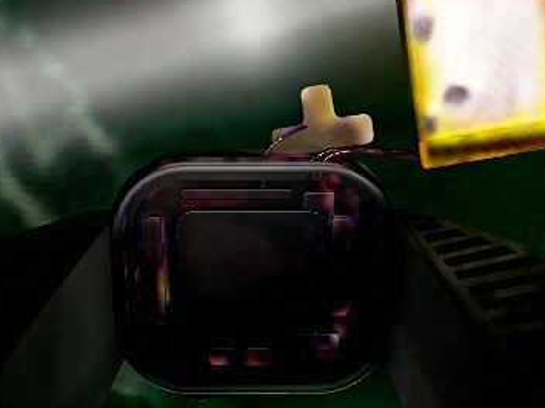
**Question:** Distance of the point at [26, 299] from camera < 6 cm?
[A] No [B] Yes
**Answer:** A

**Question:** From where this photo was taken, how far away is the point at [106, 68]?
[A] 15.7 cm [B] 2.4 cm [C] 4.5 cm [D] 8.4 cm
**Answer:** A

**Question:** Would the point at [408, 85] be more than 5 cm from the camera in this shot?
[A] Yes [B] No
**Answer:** A

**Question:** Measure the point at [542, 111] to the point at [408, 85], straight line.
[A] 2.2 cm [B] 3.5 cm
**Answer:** A

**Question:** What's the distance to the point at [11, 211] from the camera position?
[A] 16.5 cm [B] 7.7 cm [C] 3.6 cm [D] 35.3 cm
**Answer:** A

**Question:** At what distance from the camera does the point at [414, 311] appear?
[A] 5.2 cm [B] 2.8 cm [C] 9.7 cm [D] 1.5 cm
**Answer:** C

